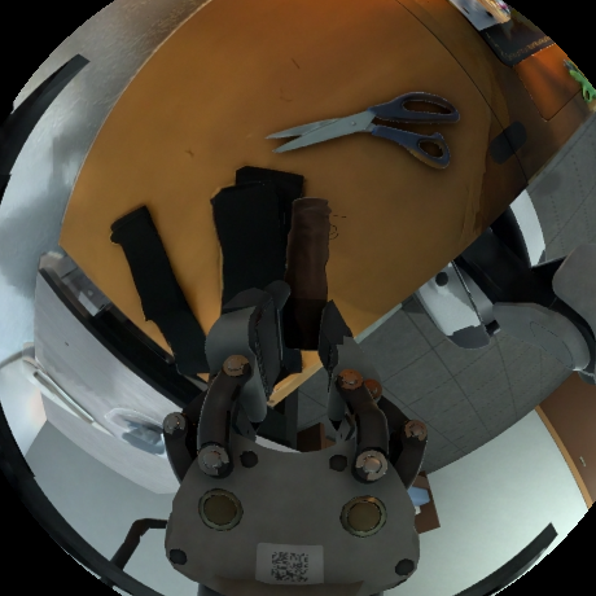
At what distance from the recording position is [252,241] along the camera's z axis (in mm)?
240

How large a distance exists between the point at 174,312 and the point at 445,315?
32.36 inches

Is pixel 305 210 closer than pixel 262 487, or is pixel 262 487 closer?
pixel 262 487

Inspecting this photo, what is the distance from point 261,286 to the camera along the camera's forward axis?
264 millimetres

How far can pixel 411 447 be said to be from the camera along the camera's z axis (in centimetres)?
6.6

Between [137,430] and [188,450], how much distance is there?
58.5 cm

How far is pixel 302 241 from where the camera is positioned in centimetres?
14.0

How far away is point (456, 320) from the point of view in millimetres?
748

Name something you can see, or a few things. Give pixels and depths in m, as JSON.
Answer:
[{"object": "blue handled scissors", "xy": [397, 113], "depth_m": 0.166}, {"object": "dark brown fabric strip", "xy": [309, 303], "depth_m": 0.126}]

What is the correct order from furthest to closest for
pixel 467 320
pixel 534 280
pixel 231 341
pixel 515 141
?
pixel 467 320
pixel 534 280
pixel 515 141
pixel 231 341

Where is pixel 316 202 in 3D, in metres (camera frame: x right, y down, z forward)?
(0.014, -0.072, 0.175)

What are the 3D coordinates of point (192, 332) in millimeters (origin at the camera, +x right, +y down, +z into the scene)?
(-140, 46, 301)

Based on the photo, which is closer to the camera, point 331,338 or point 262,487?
point 262,487

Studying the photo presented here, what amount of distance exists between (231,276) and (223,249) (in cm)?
3.2

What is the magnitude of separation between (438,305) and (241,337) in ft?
2.675

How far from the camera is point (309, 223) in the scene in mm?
153

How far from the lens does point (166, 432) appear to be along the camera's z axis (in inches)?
2.73

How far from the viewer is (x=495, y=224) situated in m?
0.671
